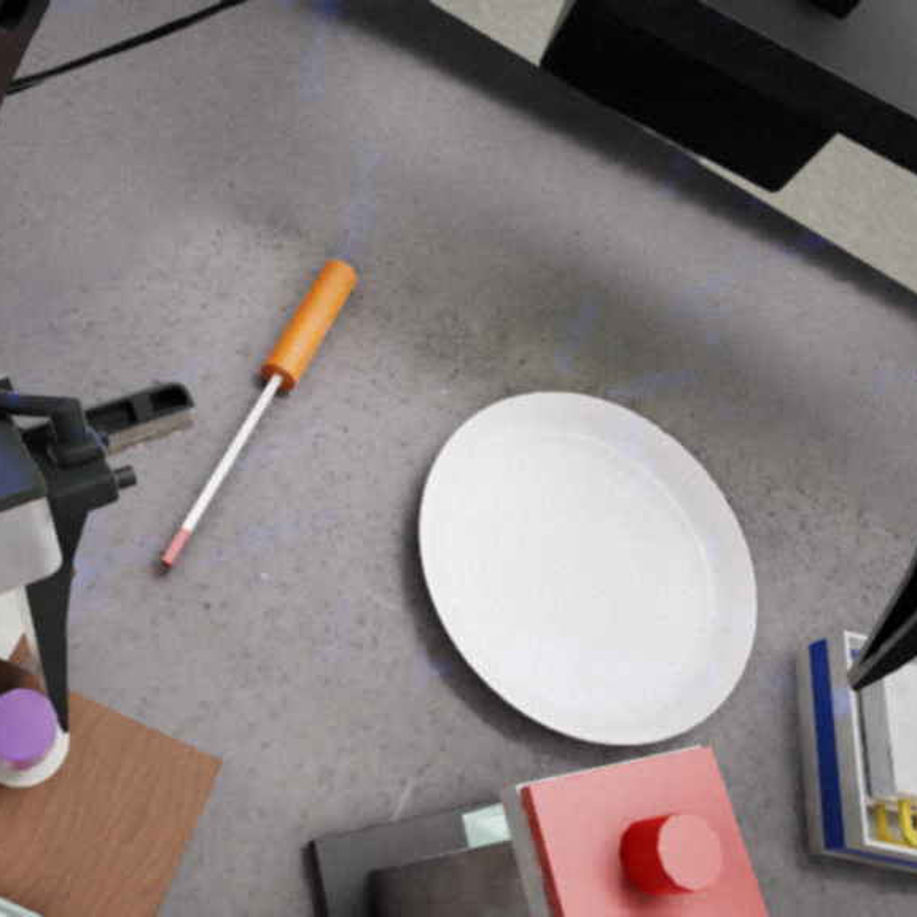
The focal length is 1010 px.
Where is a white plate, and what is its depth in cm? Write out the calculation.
Location: (543, 558)
Opposite edges: (453, 433), (722, 702)
Apparent span = √((722 − 453)² + (702 − 433)²) = 380 px
Real span ≈ 19.0 cm
Distance = focal length × real span / apparent span = 1010 × 19.0 / 380 = 50.5 cm
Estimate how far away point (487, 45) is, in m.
0.691
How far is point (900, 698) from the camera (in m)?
0.513
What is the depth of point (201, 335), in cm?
53.0
